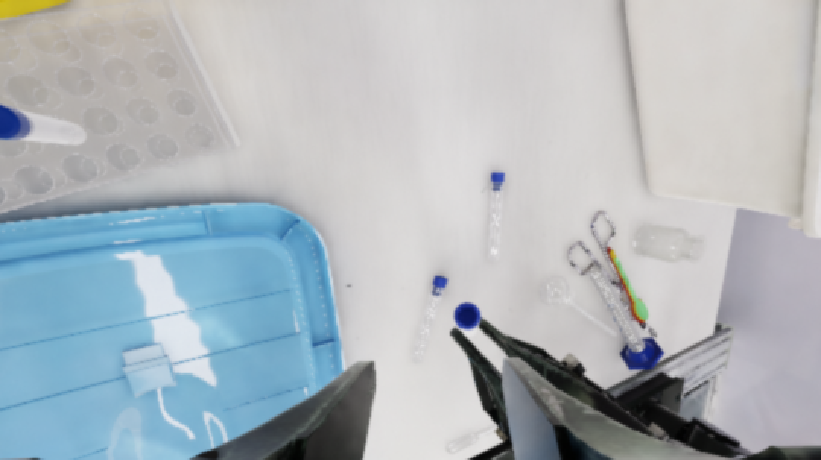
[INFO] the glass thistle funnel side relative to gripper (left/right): Right.
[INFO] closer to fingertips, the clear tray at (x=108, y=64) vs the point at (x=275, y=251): The point at (x=275, y=251).
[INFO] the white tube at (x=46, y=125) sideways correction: Left: 6.6 in.
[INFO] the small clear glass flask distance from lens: 18.2 in.
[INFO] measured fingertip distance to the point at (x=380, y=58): 9.8 in.
